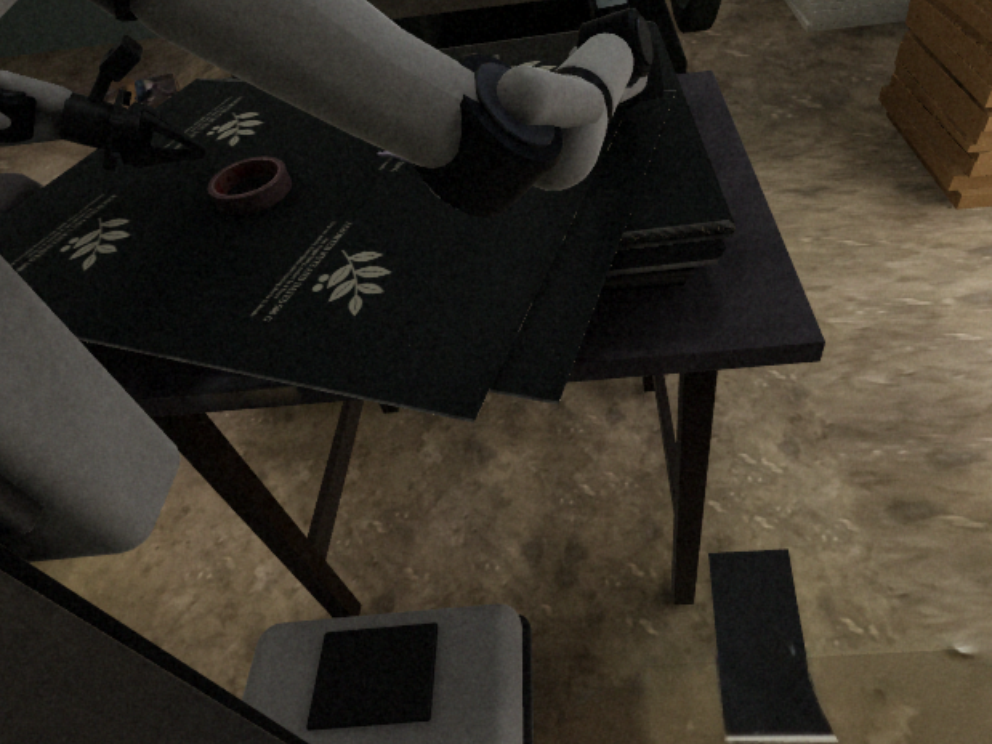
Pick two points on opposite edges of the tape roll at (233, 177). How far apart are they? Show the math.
True size: about 9.3 cm
Opposite edges: (214, 203), (285, 167)
Apparent size = sqrt((285 - 214)^2 + (203 - 167)^2) = 80 px
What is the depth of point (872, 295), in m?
1.810
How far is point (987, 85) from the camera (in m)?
1.774
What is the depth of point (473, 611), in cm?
114.2
